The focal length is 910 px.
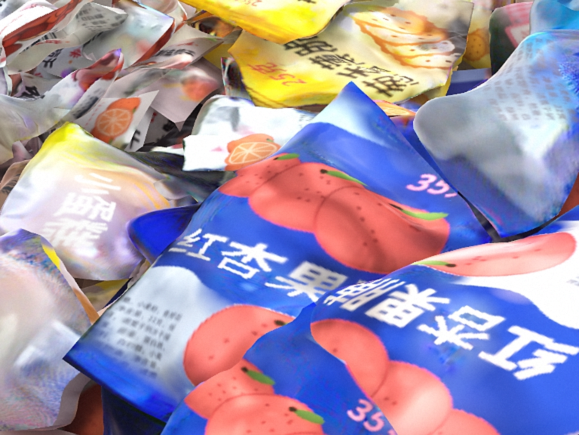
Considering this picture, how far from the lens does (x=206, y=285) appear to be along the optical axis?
18.86 inches

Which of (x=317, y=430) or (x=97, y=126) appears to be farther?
(x=97, y=126)

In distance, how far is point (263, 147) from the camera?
0.554 meters

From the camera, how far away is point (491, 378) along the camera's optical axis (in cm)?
40.7

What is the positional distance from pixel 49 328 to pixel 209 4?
0.904 feet

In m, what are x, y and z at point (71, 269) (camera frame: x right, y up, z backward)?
(-0.121, -0.029, -0.502)

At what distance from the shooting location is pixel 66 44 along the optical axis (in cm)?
64.6

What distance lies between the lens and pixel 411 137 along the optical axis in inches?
21.70

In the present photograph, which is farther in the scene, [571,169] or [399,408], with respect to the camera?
[571,169]

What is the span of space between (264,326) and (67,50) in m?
0.313

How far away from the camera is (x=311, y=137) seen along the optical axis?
53.0 centimetres

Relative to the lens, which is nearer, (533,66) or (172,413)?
(172,413)

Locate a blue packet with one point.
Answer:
(374,202)

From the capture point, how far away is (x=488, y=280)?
45.4 cm

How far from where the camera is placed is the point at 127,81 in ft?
2.107

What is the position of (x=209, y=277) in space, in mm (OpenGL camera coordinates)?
(-43, -32, -482)

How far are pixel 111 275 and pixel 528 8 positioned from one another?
14.39 inches

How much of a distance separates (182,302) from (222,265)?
0.029 m
